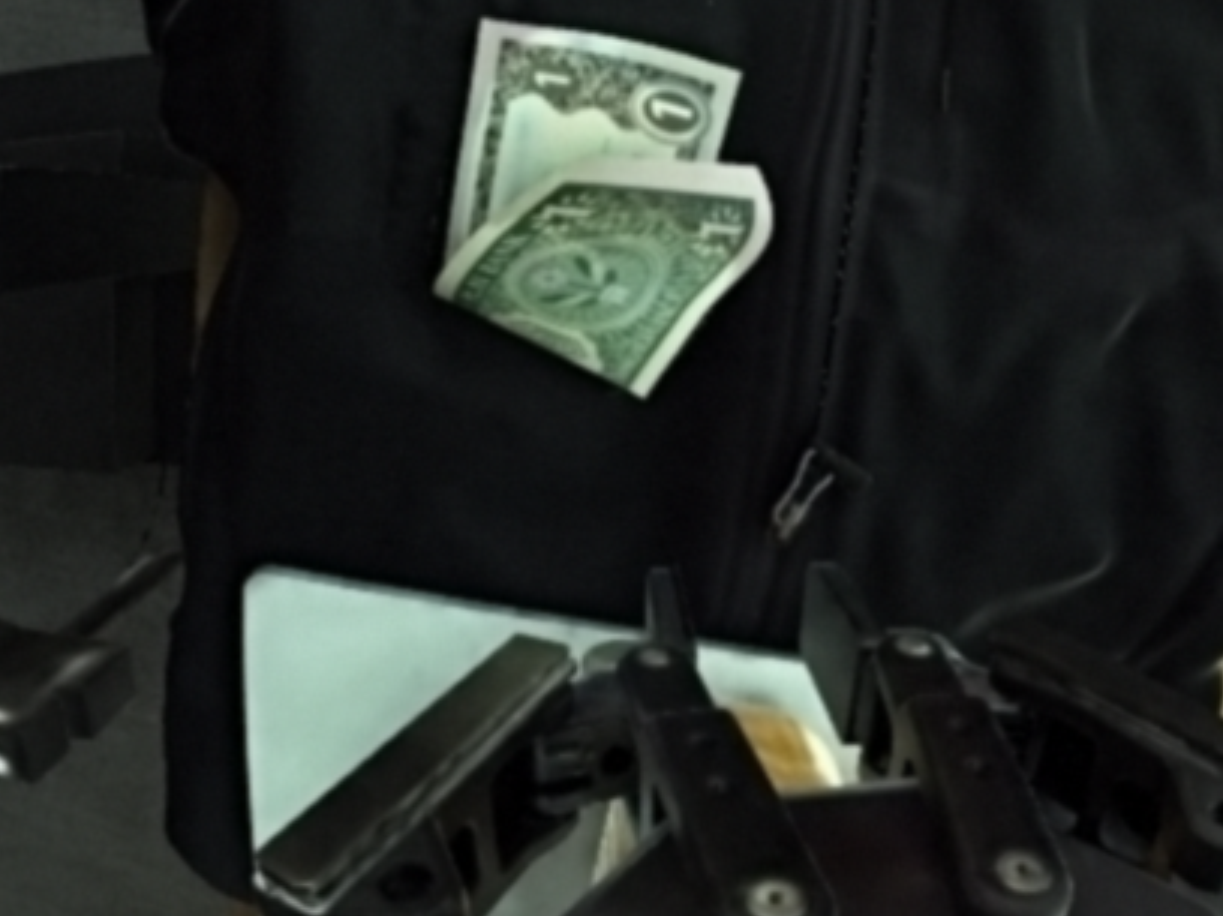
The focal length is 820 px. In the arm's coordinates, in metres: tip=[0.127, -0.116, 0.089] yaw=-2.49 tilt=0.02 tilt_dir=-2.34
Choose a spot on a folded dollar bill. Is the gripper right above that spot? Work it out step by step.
Folded dollar bill: at (602, 274)
Where the gripper would land: (692, 493)
Gap right in the picture ≈ -0.027 m
Gap up in the picture ≈ 0.067 m
Picture right, in the arm's axes = (cos(yaw), sin(yaw)) = (cos(-2.49), sin(-2.49)) = (-0.795, -0.606)
Picture up, in the arm's axes = (-sin(yaw), cos(yaw)) = (0.606, -0.795)
Move = gap right × picture right + gap up × picture up = -0.027 × (-0.795, -0.606) + 0.067 × (0.606, -0.795) = (0.062, -0.037) m
Goal = tip + move = (0.127, -0.116) + (0.062, -0.037) = (0.189, -0.153) m
Length of the move = √(0.062² + (-0.037)²) = 0.072 m
Lined up (within 0.02 m)? 0.072 ≥ 0.02, so no
